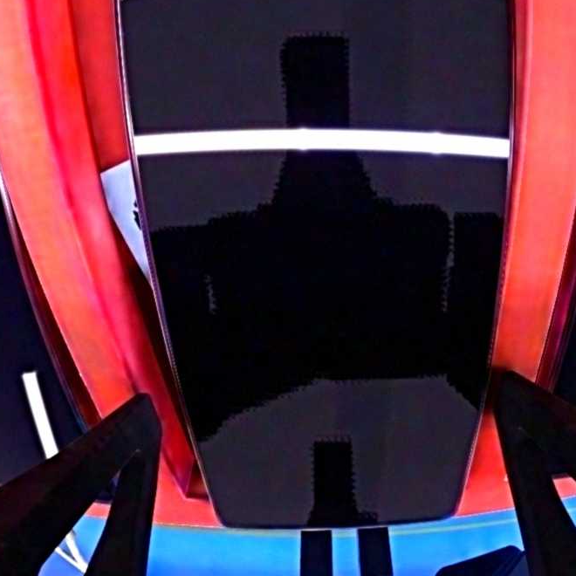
**Give me the depth of point <544, 373>. Tell me briefly.**
10.9 cm or so.

**Give me the depth of point <331, 3>. Tell me briefly.**
7.0 cm or so.

**Give me the depth of point <284, 66>. Tell me briefly.**
7.5 cm or so.

**Give me the depth of point <72, 496>. Tell me briefly.**
7.0 cm or so.

